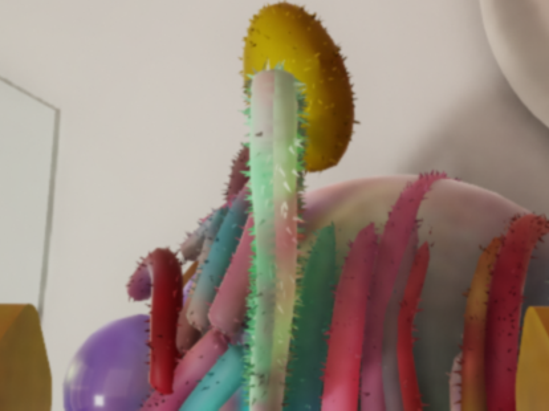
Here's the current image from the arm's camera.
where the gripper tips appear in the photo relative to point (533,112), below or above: below
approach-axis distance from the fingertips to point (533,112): 10.6 centimeters
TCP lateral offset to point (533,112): 4.6 centimeters to the right
